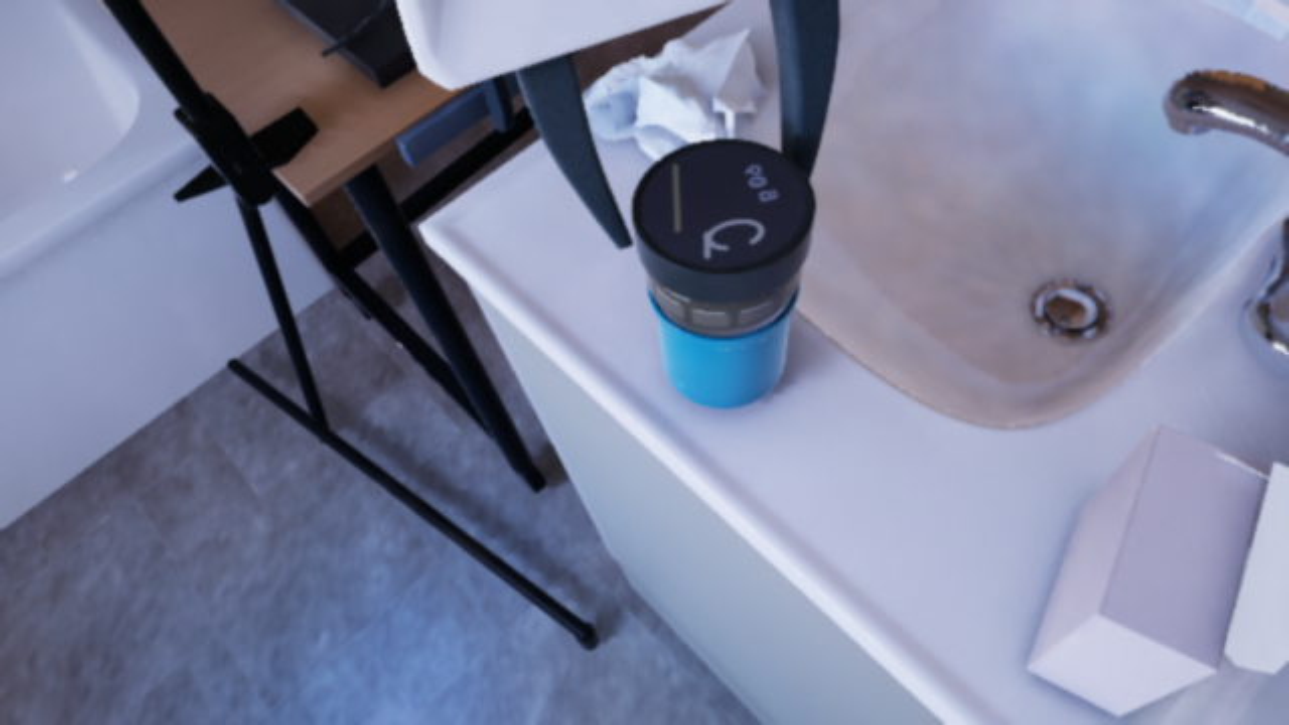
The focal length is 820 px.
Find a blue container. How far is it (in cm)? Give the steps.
Pixel: (707, 337)
Endpoints: (660, 340), (787, 336)
Span in pixels = √((787 − 660)² + (340 − 336)²) = 127 px
Actual span ≈ 6.1 cm
Distance = focal length × actual span / span in pixels = 820 × 6.1 / 127 = 39.4 cm
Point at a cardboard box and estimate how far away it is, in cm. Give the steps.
Pixel: (1185, 550)
Endpoints: (1142, 704), (1231, 451)
Span in pixels = √((1231 − 1142)² + (704 − 451)²) = 268 px
Actual span ≈ 10.0 cm
Distance = focal length × actual span / span in pixels = 820 × 10.0 / 268 = 30.6 cm
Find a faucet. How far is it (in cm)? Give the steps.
Pixel: (1225, 107)
Endpoints: (1224, 130), (1237, 72)
Span in pixels = √((1237 − 1224)² + (130 − 72)²) = 59 px
Actual span ≈ 3.0 cm
Distance = focal length × actual span / span in pixels = 820 × 3.0 / 59 = 41.7 cm
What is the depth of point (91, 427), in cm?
135.2
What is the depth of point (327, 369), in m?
1.438
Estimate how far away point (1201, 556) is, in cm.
28.4
